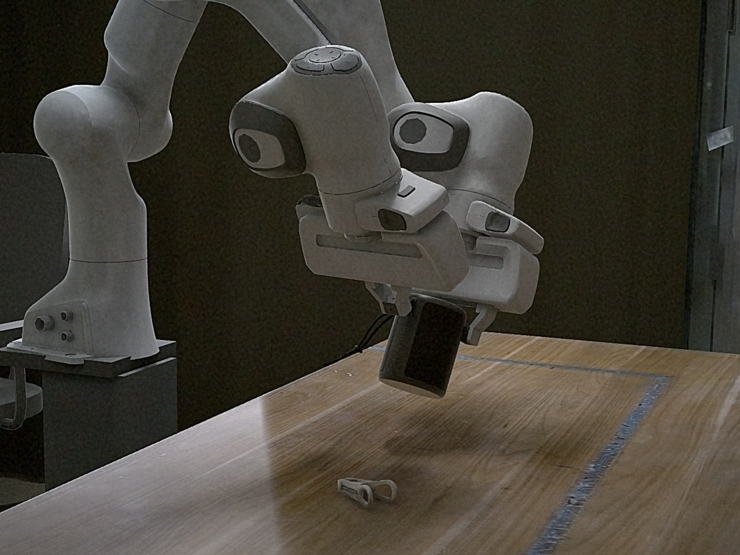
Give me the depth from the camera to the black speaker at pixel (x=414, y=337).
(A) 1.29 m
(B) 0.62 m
A
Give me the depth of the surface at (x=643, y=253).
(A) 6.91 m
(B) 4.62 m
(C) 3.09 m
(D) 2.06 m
C
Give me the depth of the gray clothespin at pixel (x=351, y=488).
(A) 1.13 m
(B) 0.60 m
A
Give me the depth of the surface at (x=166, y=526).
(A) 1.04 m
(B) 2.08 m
A
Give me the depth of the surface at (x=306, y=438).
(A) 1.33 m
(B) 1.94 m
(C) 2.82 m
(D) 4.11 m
A
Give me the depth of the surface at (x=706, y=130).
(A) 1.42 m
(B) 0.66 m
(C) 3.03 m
C
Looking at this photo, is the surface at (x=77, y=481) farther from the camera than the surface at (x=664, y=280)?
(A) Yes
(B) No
B
